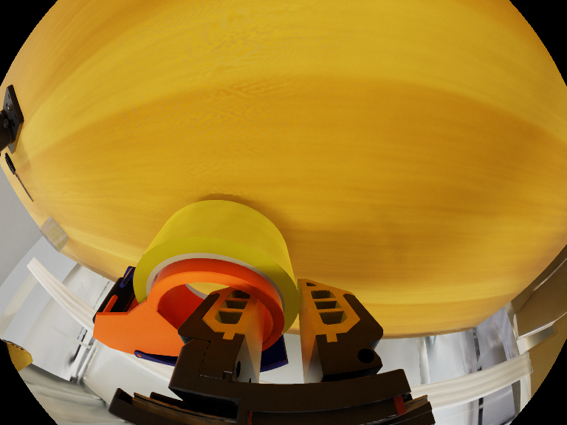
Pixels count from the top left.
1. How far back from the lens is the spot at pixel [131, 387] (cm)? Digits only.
51.9
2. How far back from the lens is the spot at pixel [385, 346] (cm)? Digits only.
70.5
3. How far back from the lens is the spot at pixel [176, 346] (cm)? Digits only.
10.2
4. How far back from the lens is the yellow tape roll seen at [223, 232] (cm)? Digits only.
9.6
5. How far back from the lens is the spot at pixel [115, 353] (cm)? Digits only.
63.0
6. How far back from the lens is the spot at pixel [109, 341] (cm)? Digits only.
9.8
